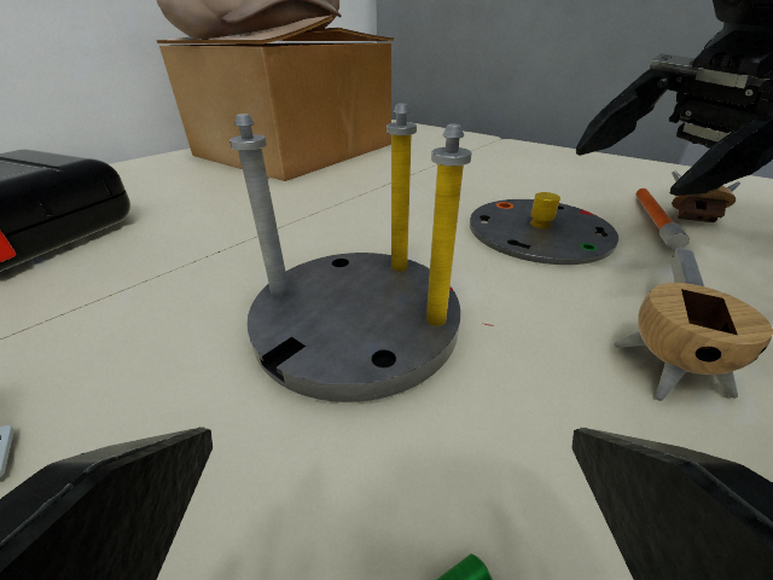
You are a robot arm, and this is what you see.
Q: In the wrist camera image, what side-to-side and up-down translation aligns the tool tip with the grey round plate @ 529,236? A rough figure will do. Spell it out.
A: Right by thirteen centimetres, up by three centimetres.
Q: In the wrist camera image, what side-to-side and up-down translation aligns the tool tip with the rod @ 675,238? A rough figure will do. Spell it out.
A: Right by twenty-five centimetres, up by three centimetres.
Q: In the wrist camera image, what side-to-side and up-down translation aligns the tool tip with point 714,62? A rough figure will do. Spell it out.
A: Right by twenty centimetres, up by fourteen centimetres.
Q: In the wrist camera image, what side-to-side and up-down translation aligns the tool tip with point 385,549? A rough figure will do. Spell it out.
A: Left by zero centimetres, down by seven centimetres.
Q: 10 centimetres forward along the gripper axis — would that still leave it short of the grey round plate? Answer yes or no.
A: Yes.
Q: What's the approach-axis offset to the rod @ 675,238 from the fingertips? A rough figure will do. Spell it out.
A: Twenty-four centimetres.
